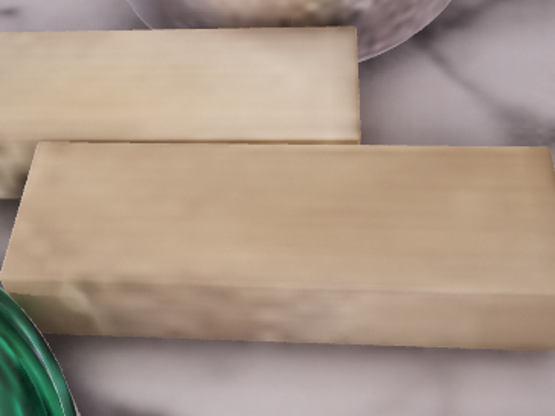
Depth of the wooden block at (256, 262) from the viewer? approximately 4.8 inches
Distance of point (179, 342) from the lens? approximately 5.2 inches
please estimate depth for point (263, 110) approximately 5.5 inches
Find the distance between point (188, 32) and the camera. approximately 5.9 inches
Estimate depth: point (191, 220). approximately 5.0 inches
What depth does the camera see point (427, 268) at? approximately 4.7 inches
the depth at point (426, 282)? approximately 4.7 inches
